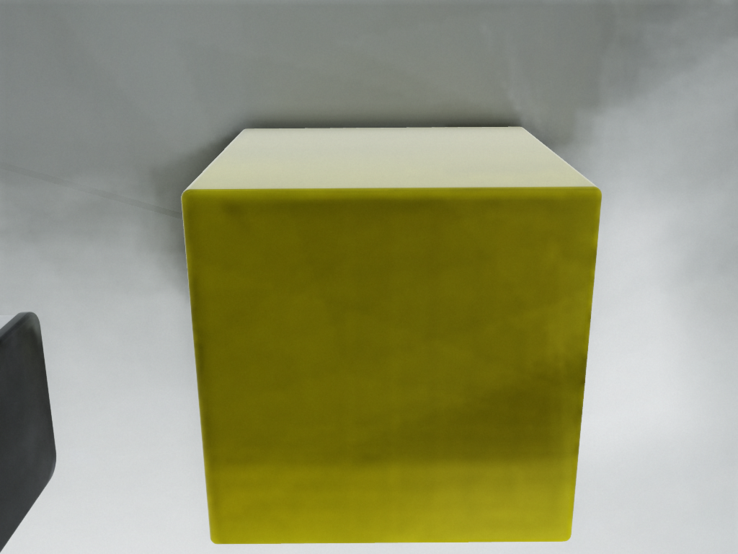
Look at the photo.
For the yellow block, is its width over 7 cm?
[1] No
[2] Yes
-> [1]
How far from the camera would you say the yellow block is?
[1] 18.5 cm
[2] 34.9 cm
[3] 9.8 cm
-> [3]
